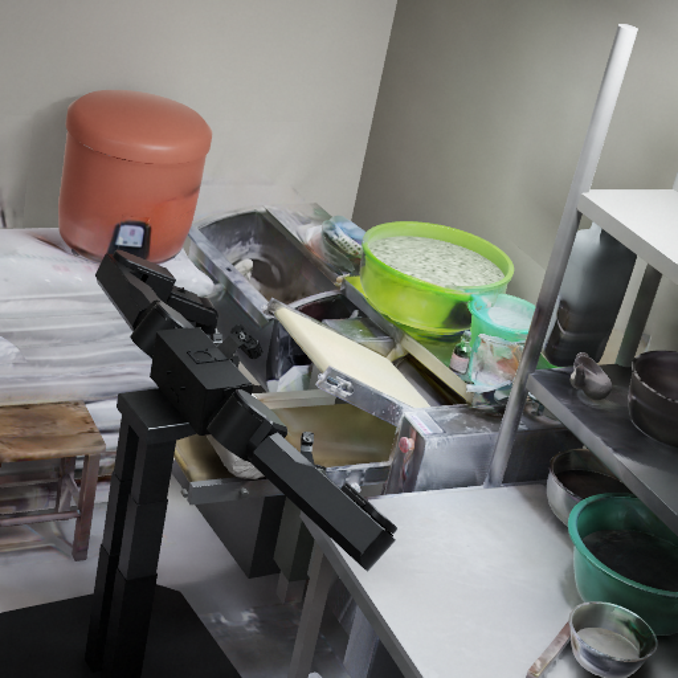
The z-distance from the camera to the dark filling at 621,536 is 3.29 m.
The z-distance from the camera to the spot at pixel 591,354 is 3.44 m.
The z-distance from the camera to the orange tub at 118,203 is 4.09 m.
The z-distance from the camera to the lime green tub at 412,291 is 3.78 m.
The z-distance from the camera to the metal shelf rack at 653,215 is 3.14 m.
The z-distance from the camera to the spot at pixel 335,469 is 3.55 m.
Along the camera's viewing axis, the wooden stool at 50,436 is 4.08 m out.
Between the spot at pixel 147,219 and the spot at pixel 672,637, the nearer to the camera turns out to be the spot at pixel 672,637.
